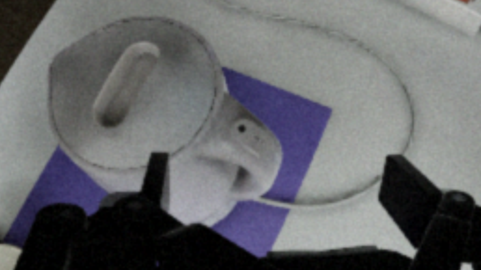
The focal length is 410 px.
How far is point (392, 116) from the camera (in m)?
0.417
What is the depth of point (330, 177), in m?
0.398
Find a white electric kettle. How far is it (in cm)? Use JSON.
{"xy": [207, 136], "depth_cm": 24.6}
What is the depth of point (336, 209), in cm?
38.3
